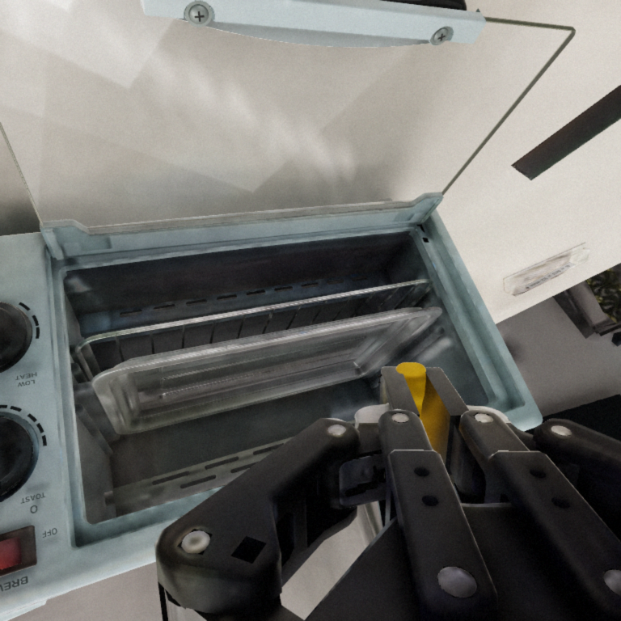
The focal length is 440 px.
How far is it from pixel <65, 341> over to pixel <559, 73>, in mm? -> 348 mm
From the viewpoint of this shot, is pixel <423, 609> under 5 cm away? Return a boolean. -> False
